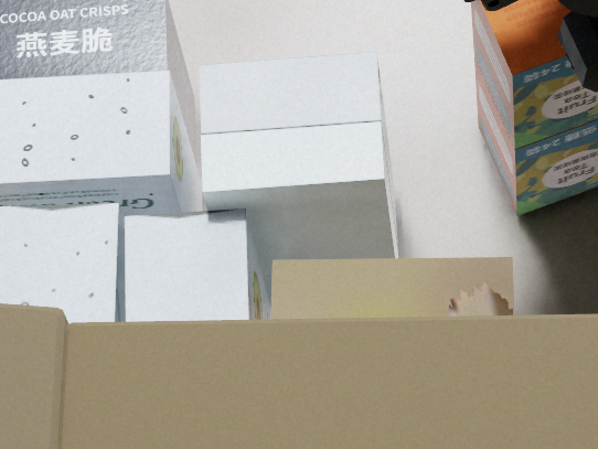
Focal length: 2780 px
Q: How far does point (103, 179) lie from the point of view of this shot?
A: approximately 1.6 metres
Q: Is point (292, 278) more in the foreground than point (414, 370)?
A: no
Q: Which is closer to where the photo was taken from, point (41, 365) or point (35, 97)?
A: point (41, 365)
